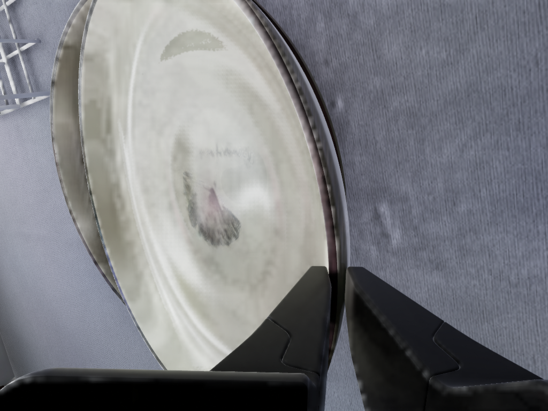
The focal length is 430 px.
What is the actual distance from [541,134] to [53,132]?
0.749ft

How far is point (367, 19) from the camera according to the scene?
5.97 inches

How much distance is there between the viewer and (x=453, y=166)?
0.489 ft

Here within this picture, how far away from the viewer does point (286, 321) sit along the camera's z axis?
75 mm

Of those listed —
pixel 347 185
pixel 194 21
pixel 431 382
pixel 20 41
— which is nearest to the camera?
pixel 431 382

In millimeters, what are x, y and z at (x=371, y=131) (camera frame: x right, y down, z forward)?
(37, -28, 162)

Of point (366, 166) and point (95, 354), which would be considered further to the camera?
point (95, 354)

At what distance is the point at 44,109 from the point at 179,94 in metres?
0.159

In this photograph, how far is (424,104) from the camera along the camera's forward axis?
0.149 m

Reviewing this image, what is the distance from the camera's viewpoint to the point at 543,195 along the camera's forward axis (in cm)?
13.6

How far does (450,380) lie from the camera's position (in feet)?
0.185

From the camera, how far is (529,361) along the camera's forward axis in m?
0.153

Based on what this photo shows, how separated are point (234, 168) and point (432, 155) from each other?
7.3cm

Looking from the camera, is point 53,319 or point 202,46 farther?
point 53,319

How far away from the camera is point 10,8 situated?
28.0 centimetres

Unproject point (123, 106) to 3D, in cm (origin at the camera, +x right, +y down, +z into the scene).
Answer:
(-7.5, -4.9, 21.4)

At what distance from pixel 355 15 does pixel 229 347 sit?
0.145 m
